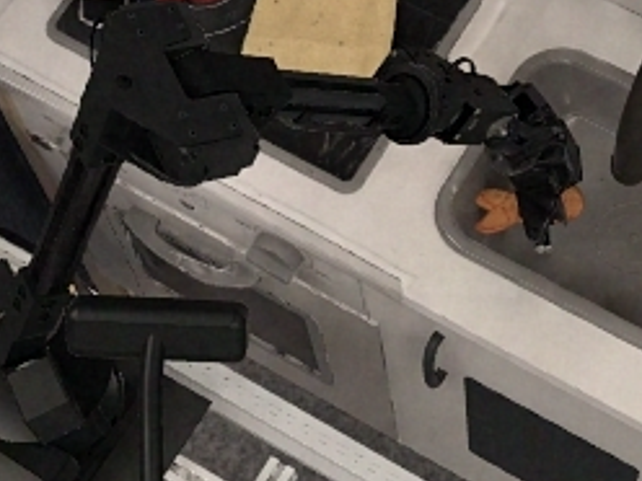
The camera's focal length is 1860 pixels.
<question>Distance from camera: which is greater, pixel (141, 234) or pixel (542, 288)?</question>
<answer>Pixel (141, 234)</answer>
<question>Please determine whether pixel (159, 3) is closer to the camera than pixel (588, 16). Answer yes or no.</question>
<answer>Yes</answer>
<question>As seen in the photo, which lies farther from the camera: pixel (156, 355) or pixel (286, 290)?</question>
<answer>Pixel (286, 290)</answer>
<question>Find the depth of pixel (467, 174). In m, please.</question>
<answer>About 1.33 meters</answer>
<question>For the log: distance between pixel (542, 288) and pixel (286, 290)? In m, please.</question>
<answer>About 0.26 meters</answer>
